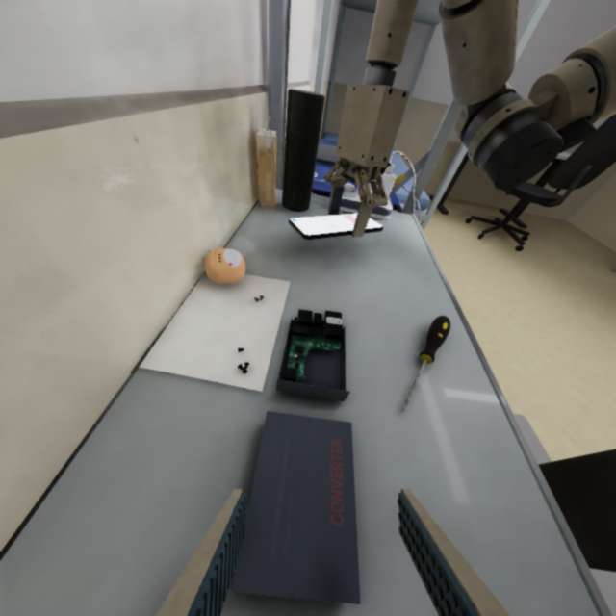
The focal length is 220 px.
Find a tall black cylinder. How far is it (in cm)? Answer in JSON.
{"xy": [308, 120], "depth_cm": 39.5}
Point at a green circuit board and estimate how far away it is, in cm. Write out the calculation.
Pixel: (327, 330)
Endpoints: (290, 343), (336, 350)
Span in the image = sqrt((336 - 290)**2 + (350 - 343)**2) = 47 px
Real span ~ 5.4 cm
Distance = focal length * real span / span in the image = 220 * 5.4 / 47 = 25.3 cm
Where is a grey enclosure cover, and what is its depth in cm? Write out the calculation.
Pixel: (280, 522)
Endpoints: (249, 501), (355, 512)
Span in the image = sqrt((355 - 249)**2 + (512 - 501)**2) = 107 px
Real span ~ 7.2 cm
Distance = focal length * real span / span in the image = 220 * 7.2 / 107 = 14.8 cm
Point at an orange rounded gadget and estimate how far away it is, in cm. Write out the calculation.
Pixel: (231, 261)
Endpoints: (205, 265), (245, 265)
Span in the image = 245 - 205 = 40 px
Real span ~ 5.2 cm
Distance = focal length * real span / span in the image = 220 * 5.2 / 40 = 28.6 cm
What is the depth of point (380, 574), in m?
0.151
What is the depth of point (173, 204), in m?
0.239
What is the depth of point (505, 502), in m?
0.188
